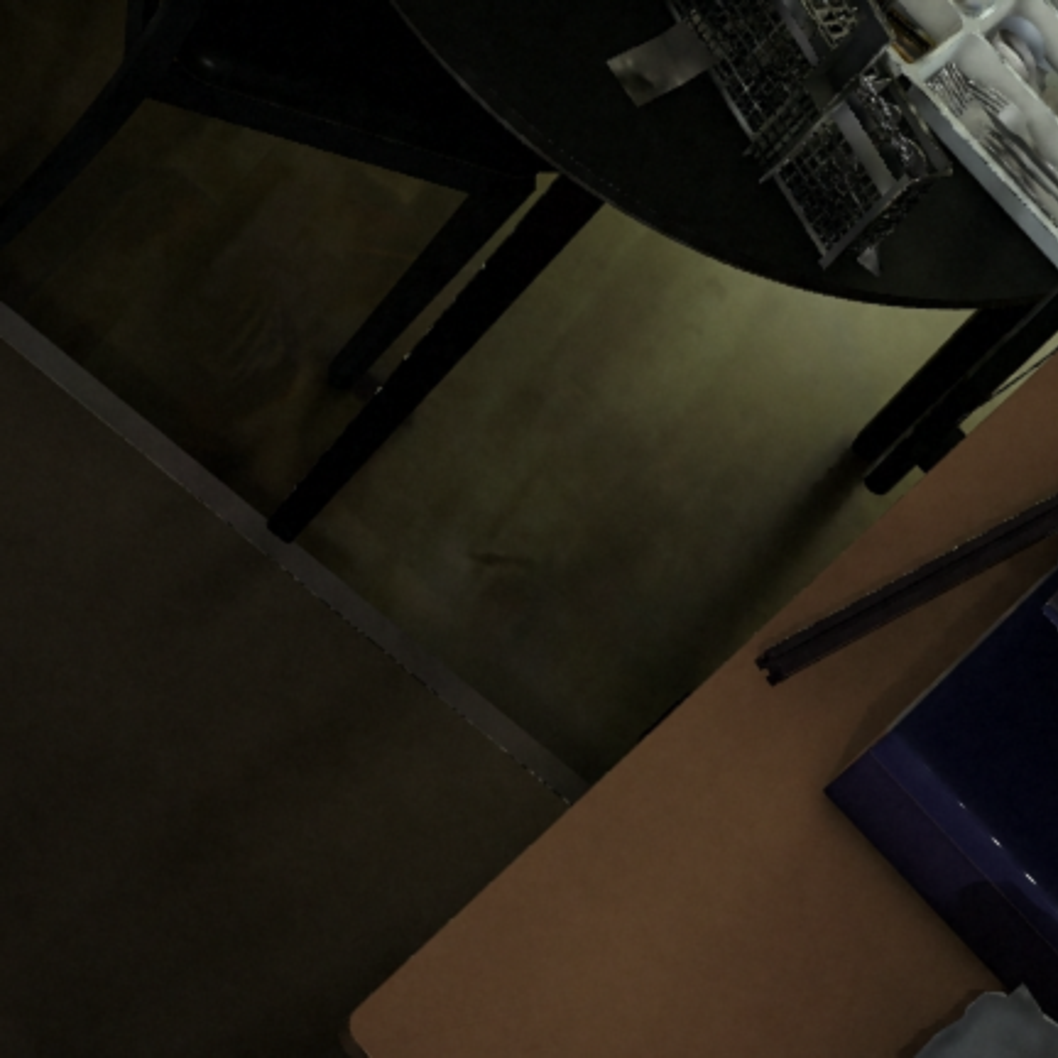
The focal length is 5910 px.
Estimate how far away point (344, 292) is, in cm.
576.5
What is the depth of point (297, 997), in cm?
536.3
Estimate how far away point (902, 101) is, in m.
5.064
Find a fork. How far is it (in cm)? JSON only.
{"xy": [1017, 126], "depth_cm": 527.1}
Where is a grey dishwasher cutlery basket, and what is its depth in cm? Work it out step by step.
Pixel: (848, 106)
Edges: (747, 136), (887, 63)
Size in pixels = √((887 - 747)² + (136 - 63)²) = 158 px
Real size ≈ 14.2 cm
Distance from the camera = focal length × real size / size in pixels = 5910 × 14.2 / 158 = 531.2 cm
